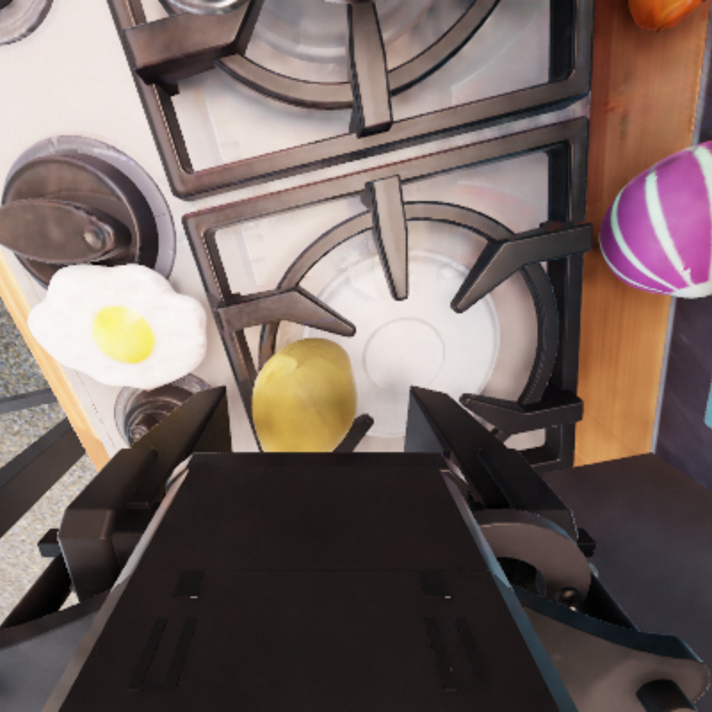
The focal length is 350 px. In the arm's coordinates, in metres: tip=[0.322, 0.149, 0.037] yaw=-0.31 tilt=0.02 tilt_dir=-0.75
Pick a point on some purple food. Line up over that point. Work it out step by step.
Purple food: at (696, 244)
Spot straight below the gripper: (316, 387)
Gap right in the picture ~ 0.112 m
Gap up in the picture ~ 0.054 m
Picture right, in the arm's axes = (cos(yaw), sin(yaw)) = (cos(-0.31), sin(-0.31)) = (0.952, -0.305)
Picture up, in the arm's axes = (-sin(yaw), cos(yaw)) = (0.305, 0.952)
Move = gap right * picture right + gap up * picture up = 0.112 * (0.952, -0.305) + 0.054 * (0.305, 0.952) = (0.123, 0.017) m
Goal = tip + move = (0.322, 0.149) + (0.123, 0.017) = (0.445, 0.166) m
Distance to move = sqrt(0.123**2 + 0.017**2) = 0.124 m
Already lined up (within 0.02 m)? 0.124 >= 0.02, so no
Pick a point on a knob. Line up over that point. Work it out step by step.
Knob: at (98, 225)
Spot straight below the gripper: (316, 387)
Gap right in the picture ~ -0.064 m
Gap up in the picture ~ 0.059 m
Picture right, in the arm's axes = (cos(yaw), sin(yaw)) = (cos(-0.31), sin(-0.31)) = (0.952, -0.305)
Picture up, in the arm's axes = (-sin(yaw), cos(yaw)) = (0.305, 0.952)
Move = gap right * picture right + gap up * picture up = -0.064 * (0.952, -0.305) + 0.059 * (0.305, 0.952) = (-0.043, 0.076) m
Goal = tip + move = (0.322, 0.149) + (-0.043, 0.076) = (0.279, 0.225) m
Distance to move = sqrt((-0.043)**2 + 0.076**2) = 0.087 m
Already lined up (within 0.02 m)? 0.087 >= 0.02, so no
